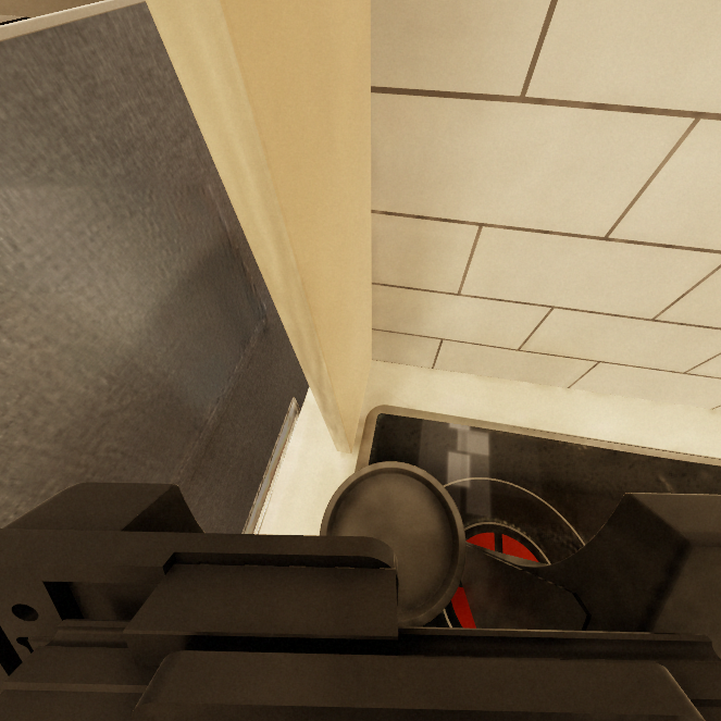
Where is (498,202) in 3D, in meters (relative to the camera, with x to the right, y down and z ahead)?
(0.055, -0.059, 0.107)

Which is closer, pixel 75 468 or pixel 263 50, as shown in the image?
pixel 263 50

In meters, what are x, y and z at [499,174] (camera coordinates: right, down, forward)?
(0.051, -0.065, 0.100)

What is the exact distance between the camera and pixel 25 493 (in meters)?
0.201

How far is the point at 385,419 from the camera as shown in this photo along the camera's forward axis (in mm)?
181

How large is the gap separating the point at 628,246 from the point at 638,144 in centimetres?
3.8

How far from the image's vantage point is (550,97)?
83mm

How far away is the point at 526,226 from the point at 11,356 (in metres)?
0.293

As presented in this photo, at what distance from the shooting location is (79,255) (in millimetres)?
217

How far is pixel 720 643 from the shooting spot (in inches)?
1.51

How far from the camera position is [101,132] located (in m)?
0.221

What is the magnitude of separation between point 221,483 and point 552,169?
52.7cm

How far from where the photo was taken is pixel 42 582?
0.120 feet

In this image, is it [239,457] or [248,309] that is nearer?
[248,309]

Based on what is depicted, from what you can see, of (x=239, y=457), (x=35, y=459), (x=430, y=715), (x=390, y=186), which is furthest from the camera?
(x=239, y=457)

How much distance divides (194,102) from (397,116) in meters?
0.079

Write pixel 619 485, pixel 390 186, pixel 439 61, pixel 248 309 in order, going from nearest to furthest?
pixel 439 61, pixel 390 186, pixel 619 485, pixel 248 309

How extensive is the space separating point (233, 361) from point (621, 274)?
43.6cm

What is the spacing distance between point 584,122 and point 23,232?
0.931ft

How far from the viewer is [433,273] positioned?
0.139 metres

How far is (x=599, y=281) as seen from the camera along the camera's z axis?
121 mm

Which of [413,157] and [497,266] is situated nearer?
[413,157]

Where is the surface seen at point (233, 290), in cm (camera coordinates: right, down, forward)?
(-16.8, -8.9, 40.3)
